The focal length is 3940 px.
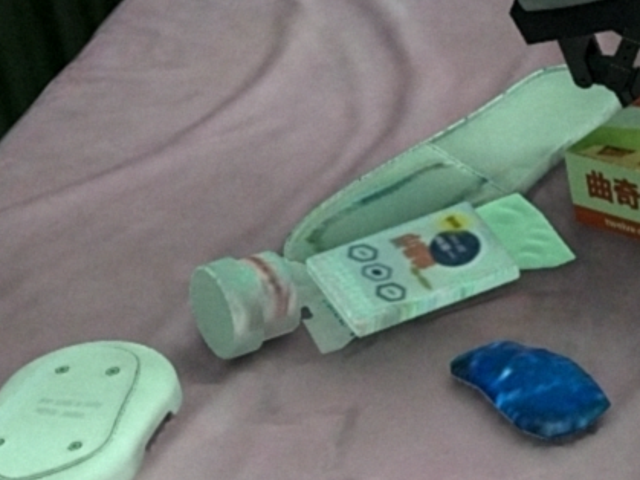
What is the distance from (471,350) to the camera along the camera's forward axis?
7.217ft

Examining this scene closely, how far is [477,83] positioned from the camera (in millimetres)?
2503

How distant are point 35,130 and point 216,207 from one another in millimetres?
187

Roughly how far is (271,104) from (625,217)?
0.325m

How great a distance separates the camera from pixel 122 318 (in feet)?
7.625

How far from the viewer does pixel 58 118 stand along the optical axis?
2567mm

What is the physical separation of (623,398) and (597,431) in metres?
0.034

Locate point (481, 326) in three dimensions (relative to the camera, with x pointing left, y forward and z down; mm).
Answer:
(-92, 2242, 49)

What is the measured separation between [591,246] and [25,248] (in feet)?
1.185

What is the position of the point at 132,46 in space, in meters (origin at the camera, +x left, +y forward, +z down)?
(0.126, 2.639, -0.129)

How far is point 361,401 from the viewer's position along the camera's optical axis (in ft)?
7.204

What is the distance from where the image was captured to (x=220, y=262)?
224.8cm

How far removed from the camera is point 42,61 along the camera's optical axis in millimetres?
3078

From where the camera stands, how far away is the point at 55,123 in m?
2.561
